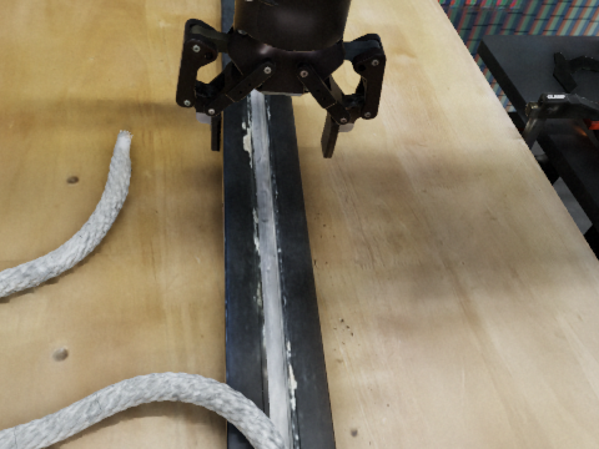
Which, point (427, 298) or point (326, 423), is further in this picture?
point (427, 298)

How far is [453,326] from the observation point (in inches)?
17.52

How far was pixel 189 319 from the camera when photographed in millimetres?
411

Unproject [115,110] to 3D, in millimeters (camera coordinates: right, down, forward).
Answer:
(-173, -107, 535)

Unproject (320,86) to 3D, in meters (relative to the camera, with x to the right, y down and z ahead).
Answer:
(0.015, -0.099, 0.412)

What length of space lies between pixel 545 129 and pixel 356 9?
0.28 meters

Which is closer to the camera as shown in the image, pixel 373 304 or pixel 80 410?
pixel 80 410

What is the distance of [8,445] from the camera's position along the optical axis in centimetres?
32.5

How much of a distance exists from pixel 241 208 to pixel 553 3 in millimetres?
1251

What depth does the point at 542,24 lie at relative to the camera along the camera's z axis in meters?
1.43

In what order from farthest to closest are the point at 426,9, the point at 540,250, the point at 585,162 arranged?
the point at 426,9
the point at 585,162
the point at 540,250

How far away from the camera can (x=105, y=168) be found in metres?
0.49

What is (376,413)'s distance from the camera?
390mm

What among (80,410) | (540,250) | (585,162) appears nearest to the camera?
(80,410)

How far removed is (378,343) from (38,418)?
0.23 metres

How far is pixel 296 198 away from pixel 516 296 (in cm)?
19.7

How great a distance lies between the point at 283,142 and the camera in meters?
0.52

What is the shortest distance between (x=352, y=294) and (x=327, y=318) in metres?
0.03

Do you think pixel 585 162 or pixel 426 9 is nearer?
pixel 585 162

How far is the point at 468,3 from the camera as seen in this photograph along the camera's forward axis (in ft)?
4.38

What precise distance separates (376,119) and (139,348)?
0.34 metres

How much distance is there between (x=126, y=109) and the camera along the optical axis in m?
0.54

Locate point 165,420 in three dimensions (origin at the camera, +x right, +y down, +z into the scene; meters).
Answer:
(-0.086, 0.125, 0.364)
